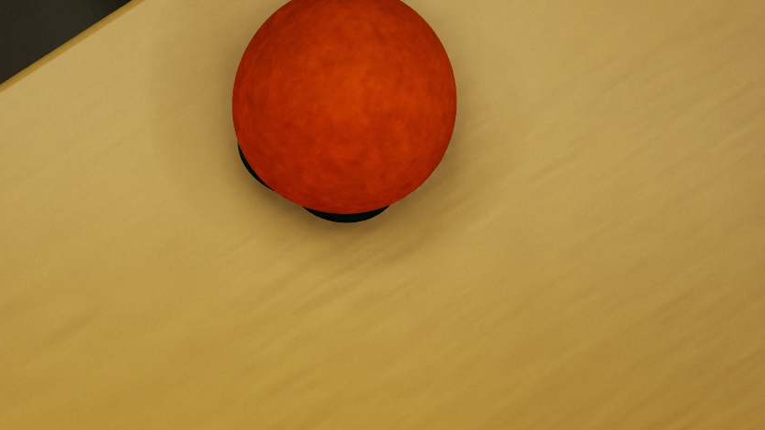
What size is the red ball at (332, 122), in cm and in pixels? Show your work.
Real size ≈ 4.8 cm
Endpoints: (288, 199), (403, 1)
Size in the image = √((403 - 288)² + (199 - 1)²) = 229 px
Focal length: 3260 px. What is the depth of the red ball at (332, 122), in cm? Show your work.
Depth = focal length · real size / size in the image = 3260 · 4.8 / 229 = 68.3 cm
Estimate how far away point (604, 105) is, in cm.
71.0
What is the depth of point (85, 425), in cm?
68.2
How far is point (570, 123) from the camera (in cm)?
70.9
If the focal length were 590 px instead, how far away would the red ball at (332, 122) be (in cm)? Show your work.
Depth = focal length · real size / size in the image = 590 · 4.8 / 229 = 12.4 cm
